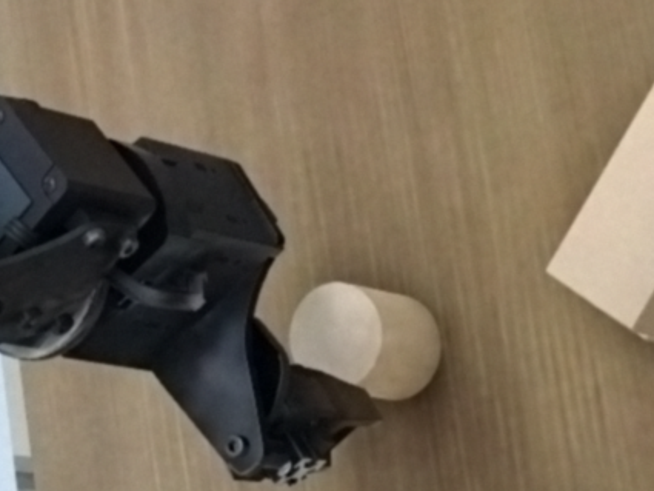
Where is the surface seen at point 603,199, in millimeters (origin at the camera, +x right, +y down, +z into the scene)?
(69, -11, 747)

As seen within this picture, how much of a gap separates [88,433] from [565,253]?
178 millimetres

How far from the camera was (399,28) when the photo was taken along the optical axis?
2.700 ft

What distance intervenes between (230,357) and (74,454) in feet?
0.581

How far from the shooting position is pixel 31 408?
87.6 cm

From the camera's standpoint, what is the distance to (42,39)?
0.891m

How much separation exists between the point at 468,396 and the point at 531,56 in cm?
9.2

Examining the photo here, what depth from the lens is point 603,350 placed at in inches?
30.55

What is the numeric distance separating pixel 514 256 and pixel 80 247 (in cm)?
18.6

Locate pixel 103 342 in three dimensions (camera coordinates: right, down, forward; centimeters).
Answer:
(-5.1, 2.2, 68.9)

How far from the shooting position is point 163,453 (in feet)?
2.782

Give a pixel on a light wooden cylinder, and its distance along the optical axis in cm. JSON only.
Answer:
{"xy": [379, 337], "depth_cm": 77.7}

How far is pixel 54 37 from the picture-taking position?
88.9cm

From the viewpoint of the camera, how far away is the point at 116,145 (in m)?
0.674

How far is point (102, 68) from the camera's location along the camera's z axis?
878 mm
